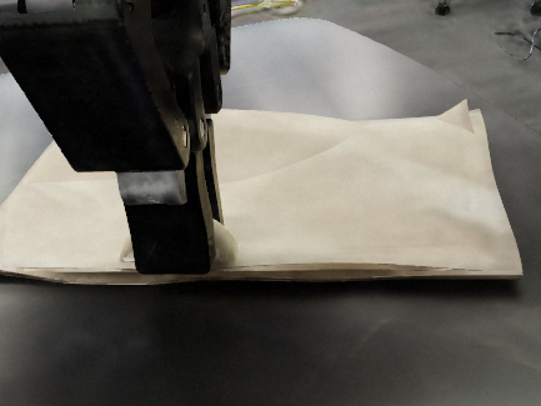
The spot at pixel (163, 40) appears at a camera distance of 7.7 in.
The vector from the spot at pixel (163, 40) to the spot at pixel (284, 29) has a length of 10.8 in.
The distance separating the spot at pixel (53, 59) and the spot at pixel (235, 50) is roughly 11.3 in.
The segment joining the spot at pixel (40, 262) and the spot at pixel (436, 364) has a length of 4.6 in.
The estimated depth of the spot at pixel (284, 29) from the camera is 18.2 in.
